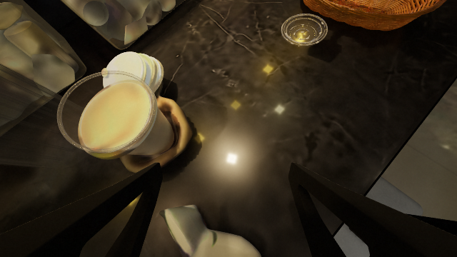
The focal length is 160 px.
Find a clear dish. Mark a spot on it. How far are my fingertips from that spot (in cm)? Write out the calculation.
Where the fingertips would meet: pixel (225, 169), depth ≈ 11.3 cm
Clear dish: pixel (308, 26), depth ≈ 33.1 cm
Ahead = object depth − fingertip depth = 33.1 − 11.3 = 21.8 cm
Right of the fingertips ≈ 16.4 cm
Down from the fingertips ≈ -23.7 cm
Straight-line distance = √(ahead² + right² + down²) = √(21.8² + 16.4² + (-23.7)²) = 36.1 cm
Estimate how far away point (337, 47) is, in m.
0.305
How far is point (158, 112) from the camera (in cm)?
21.3
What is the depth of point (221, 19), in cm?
37.8
